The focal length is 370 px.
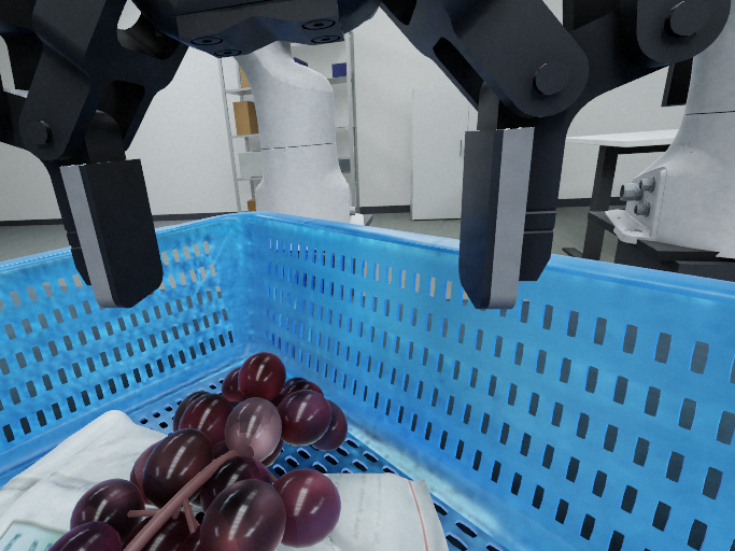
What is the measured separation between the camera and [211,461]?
0.349 ft

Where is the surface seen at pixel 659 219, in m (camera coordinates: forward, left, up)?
(0.491, -0.311, 0.066)

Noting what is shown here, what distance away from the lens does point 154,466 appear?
9.7 centimetres

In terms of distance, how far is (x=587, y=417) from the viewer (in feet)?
0.756

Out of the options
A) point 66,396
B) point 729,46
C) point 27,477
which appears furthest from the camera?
point 729,46

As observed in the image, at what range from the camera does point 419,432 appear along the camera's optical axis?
7.41 inches

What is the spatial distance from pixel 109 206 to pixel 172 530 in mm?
84

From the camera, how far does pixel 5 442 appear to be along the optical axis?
163mm

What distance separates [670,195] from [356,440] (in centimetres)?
46.4

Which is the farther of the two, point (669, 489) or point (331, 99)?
point (331, 99)

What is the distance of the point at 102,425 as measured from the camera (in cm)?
16.4

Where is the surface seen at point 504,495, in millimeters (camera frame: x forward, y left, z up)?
(166, -49, -86)

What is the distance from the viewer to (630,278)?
13.3 centimetres

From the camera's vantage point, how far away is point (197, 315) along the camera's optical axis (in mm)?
240

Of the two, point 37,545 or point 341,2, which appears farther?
point 37,545

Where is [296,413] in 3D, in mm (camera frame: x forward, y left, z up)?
(132, 28, -49)

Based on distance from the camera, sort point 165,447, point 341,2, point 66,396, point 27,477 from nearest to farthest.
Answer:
point 341,2, point 165,447, point 27,477, point 66,396

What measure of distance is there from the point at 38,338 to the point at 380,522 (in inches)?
7.61

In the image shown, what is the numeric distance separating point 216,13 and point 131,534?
123mm

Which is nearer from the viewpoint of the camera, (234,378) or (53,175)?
(53,175)

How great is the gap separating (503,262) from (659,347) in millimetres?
275

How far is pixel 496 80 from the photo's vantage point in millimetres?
68
